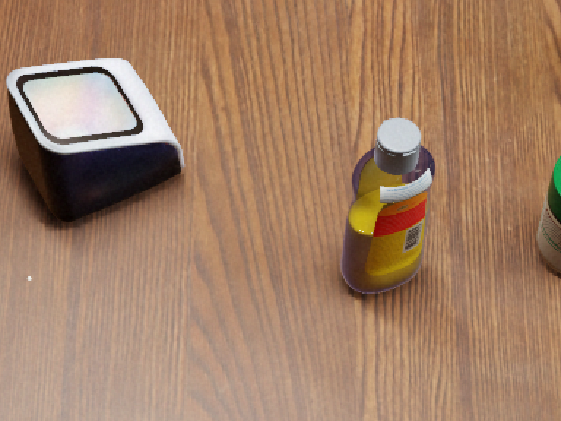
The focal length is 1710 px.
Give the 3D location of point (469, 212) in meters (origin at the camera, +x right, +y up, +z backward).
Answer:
(0.143, -0.002, -1.294)

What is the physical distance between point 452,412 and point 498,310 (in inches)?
3.68

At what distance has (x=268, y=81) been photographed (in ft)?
4.471

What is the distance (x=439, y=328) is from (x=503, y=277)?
6.7 centimetres

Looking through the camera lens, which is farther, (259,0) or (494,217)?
(259,0)

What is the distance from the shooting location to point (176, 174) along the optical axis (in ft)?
4.253

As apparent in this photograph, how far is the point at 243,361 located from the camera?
121.3 centimetres

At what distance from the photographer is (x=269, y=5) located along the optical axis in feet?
4.625

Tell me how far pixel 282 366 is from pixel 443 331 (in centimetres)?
12.0

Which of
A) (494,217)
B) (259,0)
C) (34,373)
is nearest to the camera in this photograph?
(34,373)

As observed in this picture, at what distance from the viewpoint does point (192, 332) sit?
1.226 meters

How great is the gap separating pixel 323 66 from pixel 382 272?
0.724 feet

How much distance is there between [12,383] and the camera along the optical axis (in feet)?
3.929

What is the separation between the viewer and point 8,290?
48.90 inches

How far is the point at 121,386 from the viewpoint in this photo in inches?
47.19

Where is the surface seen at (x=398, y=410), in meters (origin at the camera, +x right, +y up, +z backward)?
(0.082, -0.140, -1.194)

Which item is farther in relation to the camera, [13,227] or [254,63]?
[254,63]
